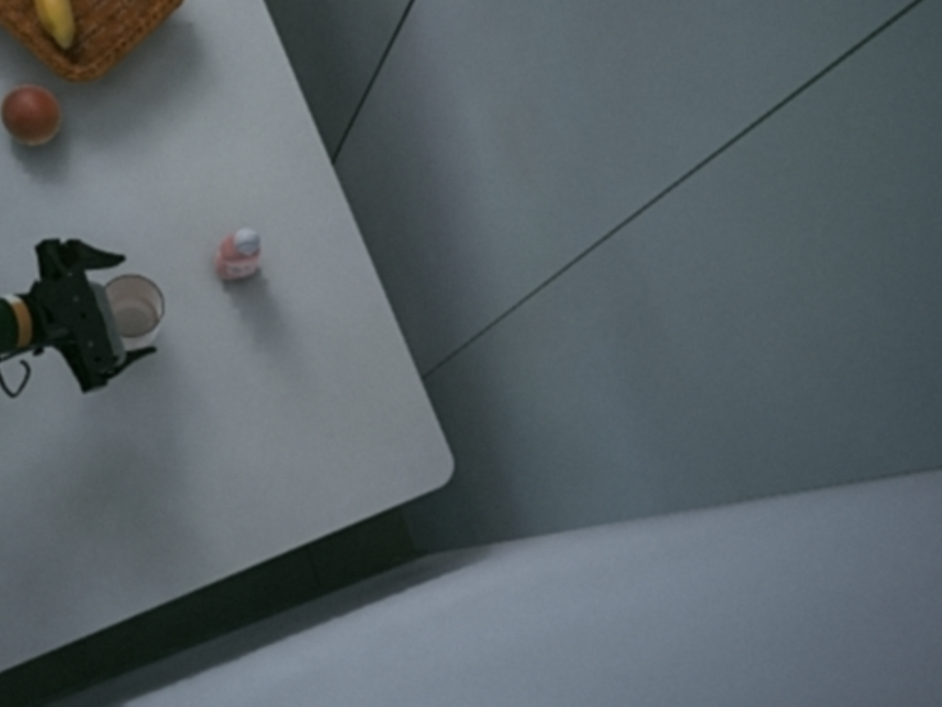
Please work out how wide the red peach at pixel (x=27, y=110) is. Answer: Approximately 0.06 meters.
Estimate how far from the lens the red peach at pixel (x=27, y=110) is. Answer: Approximately 1.39 meters.
